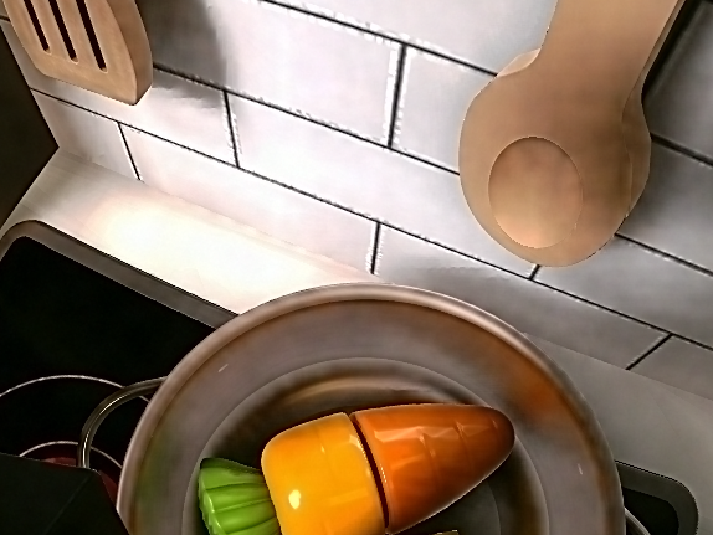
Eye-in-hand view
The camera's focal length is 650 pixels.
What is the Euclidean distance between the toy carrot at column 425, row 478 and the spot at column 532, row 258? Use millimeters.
66 millimeters
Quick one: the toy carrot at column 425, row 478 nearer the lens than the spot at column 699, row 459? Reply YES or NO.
YES
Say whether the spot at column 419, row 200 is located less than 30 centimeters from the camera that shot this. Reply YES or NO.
YES
